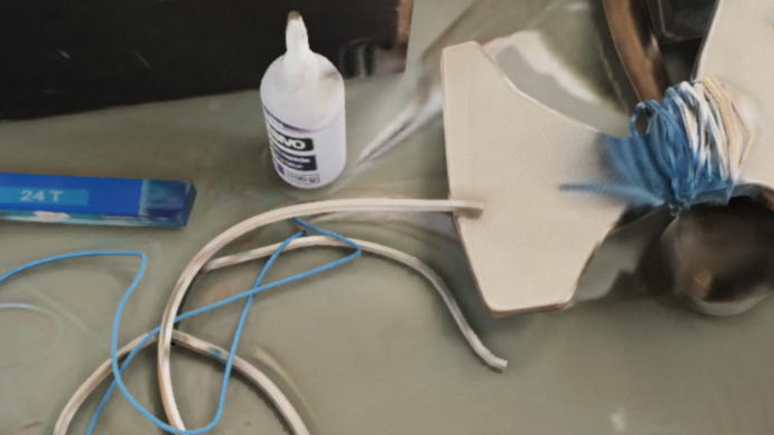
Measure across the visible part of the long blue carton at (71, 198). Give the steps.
Real span ≈ 3.2 cm
Edge pixels: (70, 223), (72, 175)
Apparent span = sqrt((72 - 70)^2 + (223 - 175)^2) = 48 px
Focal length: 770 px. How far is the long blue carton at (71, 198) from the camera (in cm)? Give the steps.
Distance from the camera = focal length * real span / apparent span = 770 * 3.2 / 48 = 51.3 cm
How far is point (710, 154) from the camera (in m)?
0.467
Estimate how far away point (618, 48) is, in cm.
55.6
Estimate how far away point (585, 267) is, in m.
0.467
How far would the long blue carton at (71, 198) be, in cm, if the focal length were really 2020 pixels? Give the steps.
Distance from the camera = focal length * real span / apparent span = 2020 * 3.2 / 48 = 134.7 cm
